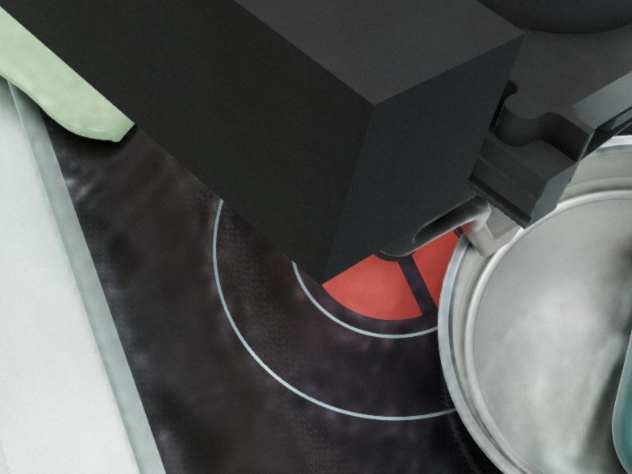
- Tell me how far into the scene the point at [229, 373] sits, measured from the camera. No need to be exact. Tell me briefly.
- 31 cm or so.
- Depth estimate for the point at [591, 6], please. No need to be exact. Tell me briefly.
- Roughly 18 cm from the viewpoint.
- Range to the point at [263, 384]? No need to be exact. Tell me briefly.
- It's 31 cm away.
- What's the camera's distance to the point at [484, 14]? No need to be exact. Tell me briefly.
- 12 cm or so.
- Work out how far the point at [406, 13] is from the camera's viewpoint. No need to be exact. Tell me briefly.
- Close to 12 cm.
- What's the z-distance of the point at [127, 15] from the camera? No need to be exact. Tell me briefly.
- Its depth is about 13 cm.
